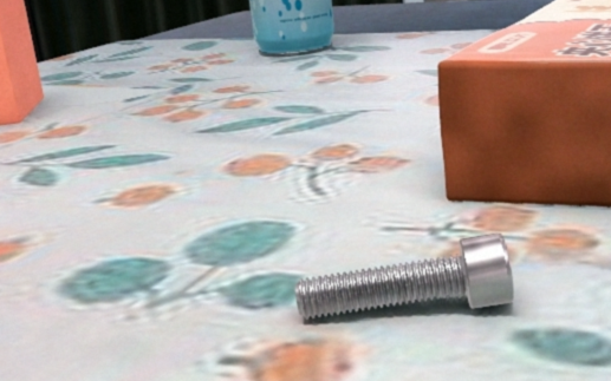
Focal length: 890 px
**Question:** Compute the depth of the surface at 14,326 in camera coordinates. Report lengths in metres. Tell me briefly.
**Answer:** The camera is separated from the surface at 14,326 by 0.230 metres.

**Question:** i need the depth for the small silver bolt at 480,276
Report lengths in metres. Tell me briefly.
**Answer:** The range from the camera to the small silver bolt at 480,276 is 0.201 metres.

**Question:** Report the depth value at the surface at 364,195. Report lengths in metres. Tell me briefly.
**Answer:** Along the camera's viewing axis, the surface at 364,195 is 0.300 metres out.

